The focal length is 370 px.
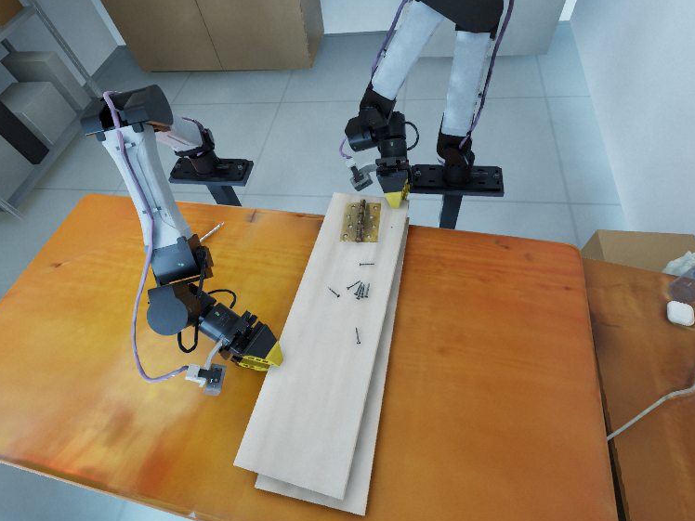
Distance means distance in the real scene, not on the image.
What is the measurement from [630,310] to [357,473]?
2.476ft

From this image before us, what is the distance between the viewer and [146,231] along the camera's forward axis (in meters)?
0.56

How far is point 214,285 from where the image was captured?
0.78 m

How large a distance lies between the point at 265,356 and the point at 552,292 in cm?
54.2

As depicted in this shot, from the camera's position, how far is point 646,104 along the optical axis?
1522 mm

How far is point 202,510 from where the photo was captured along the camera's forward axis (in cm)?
55.7

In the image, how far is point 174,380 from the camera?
0.67m

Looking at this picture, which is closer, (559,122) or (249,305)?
(249,305)

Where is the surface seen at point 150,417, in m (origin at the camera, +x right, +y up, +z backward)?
(-0.343, -0.273, -0.640)

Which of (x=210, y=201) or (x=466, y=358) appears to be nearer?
(x=466, y=358)

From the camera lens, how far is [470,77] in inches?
24.68

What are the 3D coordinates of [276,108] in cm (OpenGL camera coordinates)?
(-45.9, 98.4, -236.3)

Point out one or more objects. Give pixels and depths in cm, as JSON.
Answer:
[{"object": "small white case", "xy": [676, 308], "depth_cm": 84.2}, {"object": "brass door hinge", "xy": [357, 230], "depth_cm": 73.4}, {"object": "wooden board", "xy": [290, 439], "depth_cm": 55.0}]

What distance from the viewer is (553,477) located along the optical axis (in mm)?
544

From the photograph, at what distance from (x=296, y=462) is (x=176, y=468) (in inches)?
8.48

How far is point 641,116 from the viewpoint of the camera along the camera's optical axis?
1548 millimetres

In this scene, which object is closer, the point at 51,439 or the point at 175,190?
the point at 51,439

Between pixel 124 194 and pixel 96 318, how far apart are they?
63.17 inches
